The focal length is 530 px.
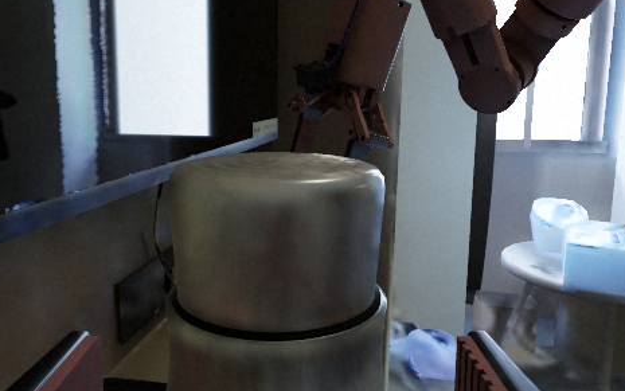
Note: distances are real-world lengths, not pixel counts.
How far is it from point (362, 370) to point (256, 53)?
99.8cm

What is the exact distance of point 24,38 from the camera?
0.385 m

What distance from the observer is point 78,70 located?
0.454m

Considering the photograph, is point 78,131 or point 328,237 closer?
point 328,237

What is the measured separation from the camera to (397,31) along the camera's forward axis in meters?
0.457

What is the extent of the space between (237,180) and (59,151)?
395mm

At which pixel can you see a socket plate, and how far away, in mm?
(140, 294), 825 mm

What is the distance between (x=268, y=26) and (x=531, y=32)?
26.90 inches

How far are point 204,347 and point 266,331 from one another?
13 mm

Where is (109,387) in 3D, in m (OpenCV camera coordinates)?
(-0.269, 0.253, 0.704)

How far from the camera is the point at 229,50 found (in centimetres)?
87.2

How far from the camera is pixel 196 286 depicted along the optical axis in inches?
4.09

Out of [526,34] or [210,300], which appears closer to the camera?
[210,300]

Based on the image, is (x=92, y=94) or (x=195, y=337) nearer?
(x=195, y=337)

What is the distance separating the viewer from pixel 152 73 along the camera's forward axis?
597 mm

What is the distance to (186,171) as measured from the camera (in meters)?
0.105

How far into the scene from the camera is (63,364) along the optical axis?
0.355ft

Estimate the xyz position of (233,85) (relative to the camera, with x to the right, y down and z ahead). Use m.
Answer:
(-0.138, -0.192, 0.905)
